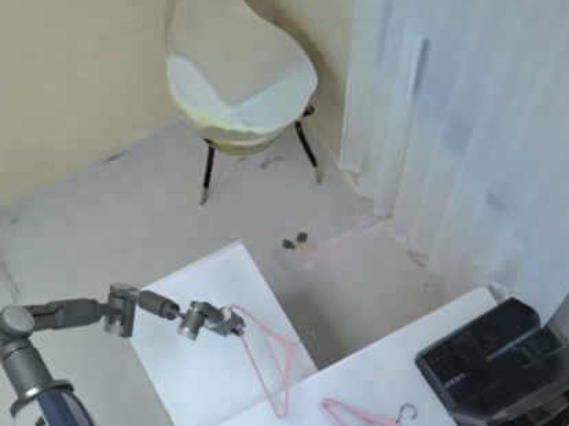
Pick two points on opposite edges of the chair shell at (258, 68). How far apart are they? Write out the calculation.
Actual size ≈ 53.8 cm
Opposite edges: (166, 68), (313, 68)
Size in pixels = 313 − 166 = 147 px
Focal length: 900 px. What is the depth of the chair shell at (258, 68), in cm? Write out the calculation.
Depth = focal length × actual size / size in pixels = 900 × 53.8 / 147 = 329.4 cm
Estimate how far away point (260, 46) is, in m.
3.362
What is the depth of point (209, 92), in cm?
330.2
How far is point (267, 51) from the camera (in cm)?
335.3
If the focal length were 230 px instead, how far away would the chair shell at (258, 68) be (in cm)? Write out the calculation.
Depth = focal length × actual size / size in pixels = 230 × 53.8 / 147 = 84.2 cm
